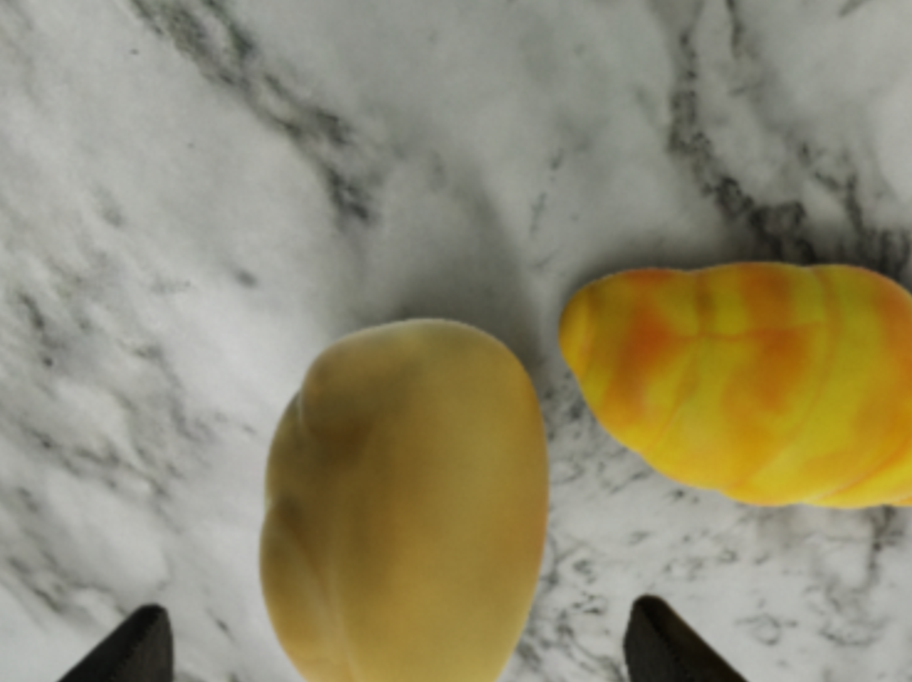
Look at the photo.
How far forward of the tool tip is the yellow croissant, along the tool axis?
(1) 2 cm (2) 7 cm (3) 1 cm (4) 3 cm
Answer: (4) 3 cm
Would the gripper have to move left or right to meet the yellow croissant?
(1) right (2) left
Answer: (1) right
Where do I need to move, side to side and up and down, to be pointing at the cream round bread at pixel x=396, y=436?
(1) left: 0 cm, down: 3 cm (2) left: 0 cm, up: 3 cm
Answer: (2) left: 0 cm, up: 3 cm
Is the robot's tool lined up with the spot at x=70, y=562, allowing 5 cm of error?
(1) Yes (2) No
Answer: (2) No
Sideways distance, fingertips to the spot at x=60, y=633?
(1) left: 11 cm (2) right: 11 cm
Answer: (1) left: 11 cm
